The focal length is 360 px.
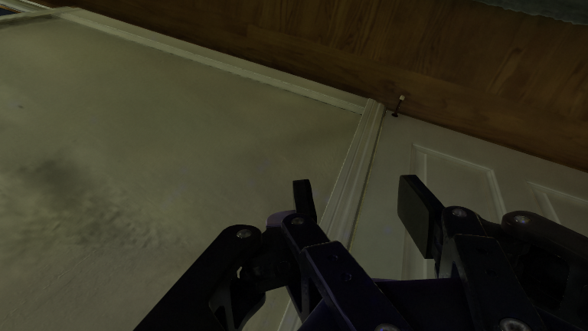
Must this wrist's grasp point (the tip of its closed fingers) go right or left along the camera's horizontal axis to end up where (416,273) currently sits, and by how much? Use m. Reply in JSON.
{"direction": "right", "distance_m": 0.208}

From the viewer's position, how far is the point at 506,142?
4.142 feet

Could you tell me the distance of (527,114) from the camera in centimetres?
119.7

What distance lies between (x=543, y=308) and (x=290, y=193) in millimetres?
693

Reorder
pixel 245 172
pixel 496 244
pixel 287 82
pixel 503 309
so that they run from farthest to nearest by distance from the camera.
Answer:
1. pixel 287 82
2. pixel 245 172
3. pixel 496 244
4. pixel 503 309

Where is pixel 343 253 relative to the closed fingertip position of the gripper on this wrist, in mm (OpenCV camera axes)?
(-15, 9, -75)

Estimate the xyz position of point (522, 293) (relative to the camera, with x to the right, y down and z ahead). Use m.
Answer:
(0.051, 0.029, 0.080)

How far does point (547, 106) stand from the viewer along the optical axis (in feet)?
3.827

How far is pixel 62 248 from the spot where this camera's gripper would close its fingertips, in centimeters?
57.8

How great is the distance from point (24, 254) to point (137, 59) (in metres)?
0.868

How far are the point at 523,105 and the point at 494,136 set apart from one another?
0.443 ft

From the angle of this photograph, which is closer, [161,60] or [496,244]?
[496,244]

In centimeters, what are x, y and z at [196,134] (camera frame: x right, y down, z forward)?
(-25.3, -8.0, 92.3)

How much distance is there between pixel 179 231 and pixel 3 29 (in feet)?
3.759

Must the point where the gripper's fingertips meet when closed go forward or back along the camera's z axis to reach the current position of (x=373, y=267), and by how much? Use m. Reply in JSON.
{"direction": "forward", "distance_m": 0.498}

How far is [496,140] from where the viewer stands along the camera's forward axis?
1.269 metres

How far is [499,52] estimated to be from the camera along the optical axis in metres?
1.132

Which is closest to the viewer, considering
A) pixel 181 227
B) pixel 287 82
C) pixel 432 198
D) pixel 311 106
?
pixel 432 198

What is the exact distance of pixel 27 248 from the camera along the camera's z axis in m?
0.560

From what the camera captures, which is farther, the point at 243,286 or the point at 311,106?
the point at 311,106

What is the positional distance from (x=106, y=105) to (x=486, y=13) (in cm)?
114.0

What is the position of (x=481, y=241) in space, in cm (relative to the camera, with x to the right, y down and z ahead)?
(5.2, 2.1, 10.0)

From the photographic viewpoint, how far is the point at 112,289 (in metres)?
0.532

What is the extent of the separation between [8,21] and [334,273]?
65.62 inches

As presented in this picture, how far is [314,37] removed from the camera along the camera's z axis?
1.287 meters

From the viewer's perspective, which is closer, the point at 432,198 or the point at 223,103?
the point at 432,198

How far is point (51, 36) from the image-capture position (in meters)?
1.262
